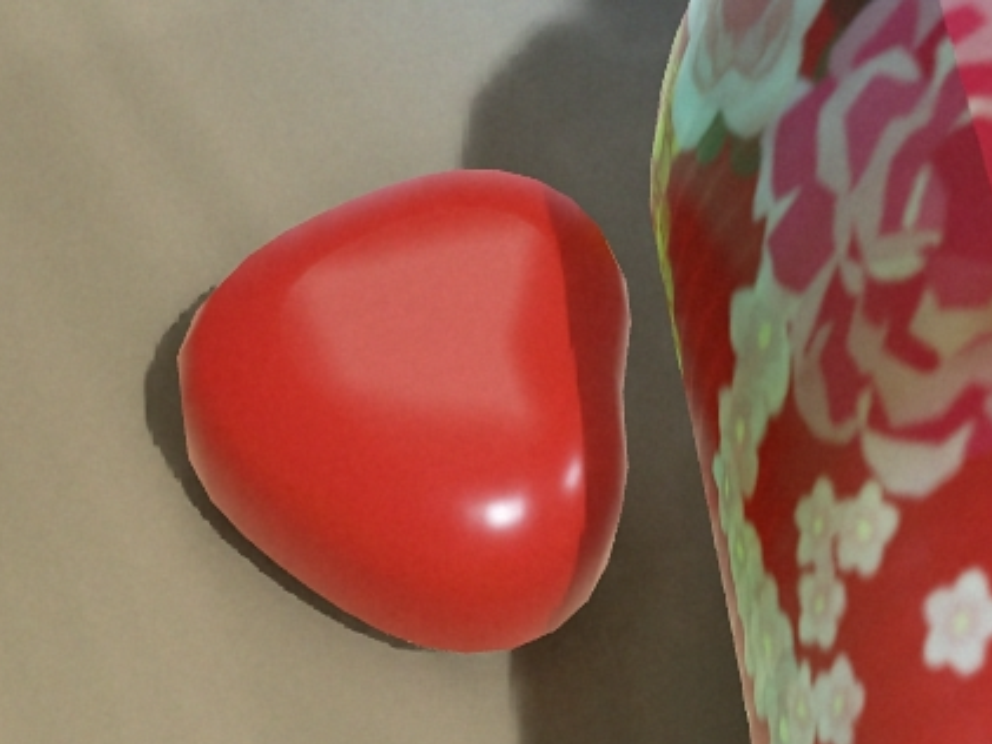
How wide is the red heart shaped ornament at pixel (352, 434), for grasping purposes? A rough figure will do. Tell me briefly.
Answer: Probably around 4 cm.
